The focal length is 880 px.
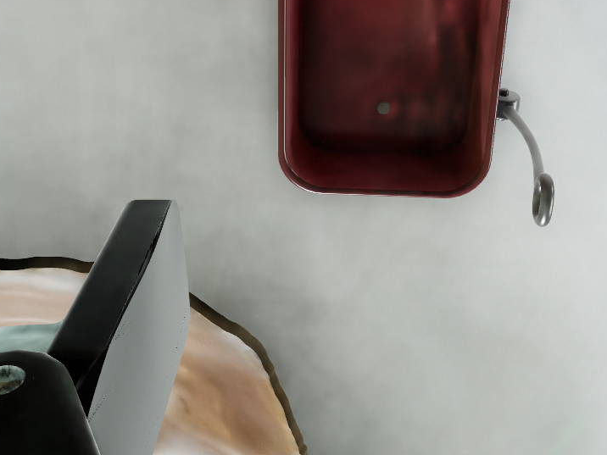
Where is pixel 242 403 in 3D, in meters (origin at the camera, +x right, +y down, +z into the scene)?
(-0.017, 0.048, 0.246)

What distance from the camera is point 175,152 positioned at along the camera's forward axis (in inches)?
9.88

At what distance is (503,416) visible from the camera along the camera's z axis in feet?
0.965

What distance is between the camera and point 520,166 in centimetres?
24.8

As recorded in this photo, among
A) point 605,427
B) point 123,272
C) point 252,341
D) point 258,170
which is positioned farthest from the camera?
point 605,427

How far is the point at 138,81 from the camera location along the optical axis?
0.241 meters

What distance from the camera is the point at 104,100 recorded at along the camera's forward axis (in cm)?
24.4

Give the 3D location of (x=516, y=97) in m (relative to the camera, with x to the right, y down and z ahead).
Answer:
(0.053, -0.032, 0.215)

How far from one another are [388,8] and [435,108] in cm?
2.8

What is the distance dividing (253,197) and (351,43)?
0.220ft

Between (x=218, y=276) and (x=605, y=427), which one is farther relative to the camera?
(x=605, y=427)

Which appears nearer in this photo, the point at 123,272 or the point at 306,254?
the point at 123,272

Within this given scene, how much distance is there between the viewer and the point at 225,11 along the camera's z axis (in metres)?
0.230

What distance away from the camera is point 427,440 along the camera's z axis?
0.301 m

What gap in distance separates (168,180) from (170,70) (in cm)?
3.3

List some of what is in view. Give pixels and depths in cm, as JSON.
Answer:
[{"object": "red toy wagon", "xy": [358, 76], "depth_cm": 21.0}]

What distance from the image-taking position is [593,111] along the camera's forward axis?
238 mm

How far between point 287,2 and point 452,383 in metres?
0.151
